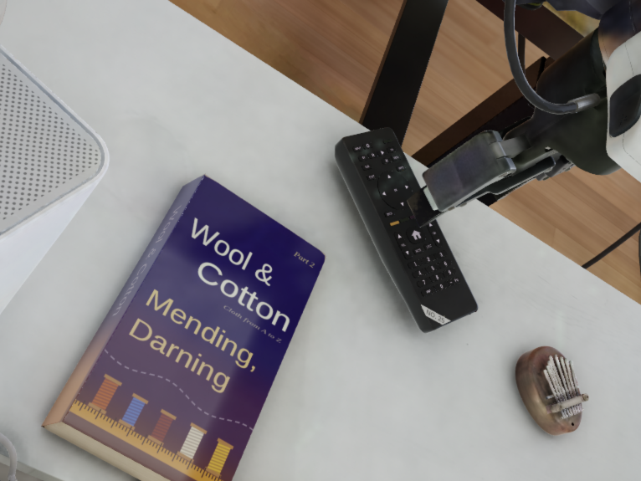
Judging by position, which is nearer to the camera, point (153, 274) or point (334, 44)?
point (153, 274)

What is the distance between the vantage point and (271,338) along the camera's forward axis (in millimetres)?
537

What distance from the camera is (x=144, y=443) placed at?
0.469 metres

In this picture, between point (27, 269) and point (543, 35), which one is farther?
point (543, 35)

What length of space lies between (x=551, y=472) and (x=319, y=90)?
1.021 metres

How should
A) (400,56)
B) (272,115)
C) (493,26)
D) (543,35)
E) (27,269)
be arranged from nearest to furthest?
(27,269), (272,115), (543,35), (400,56), (493,26)

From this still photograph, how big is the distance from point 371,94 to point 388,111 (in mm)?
43

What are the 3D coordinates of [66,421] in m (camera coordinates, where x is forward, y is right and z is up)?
(0.453, -0.138, -0.099)

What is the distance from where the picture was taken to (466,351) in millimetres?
658

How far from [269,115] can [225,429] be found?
0.844 ft

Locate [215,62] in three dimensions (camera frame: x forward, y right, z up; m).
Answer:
(0.638, -0.081, 0.137)

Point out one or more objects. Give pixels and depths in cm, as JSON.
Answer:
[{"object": "purple paperback book", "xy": [192, 348], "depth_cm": 50.7}, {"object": "brown kalimba", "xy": [536, 376], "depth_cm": 66.1}, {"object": "black remote control", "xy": [431, 260], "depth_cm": 63.3}]

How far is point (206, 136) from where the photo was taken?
60.7 cm

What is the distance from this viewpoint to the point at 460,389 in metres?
0.641

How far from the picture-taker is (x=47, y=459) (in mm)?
468

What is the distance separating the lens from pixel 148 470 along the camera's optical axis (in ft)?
1.538

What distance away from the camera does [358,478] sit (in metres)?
0.566

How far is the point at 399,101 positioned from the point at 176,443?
1.073m
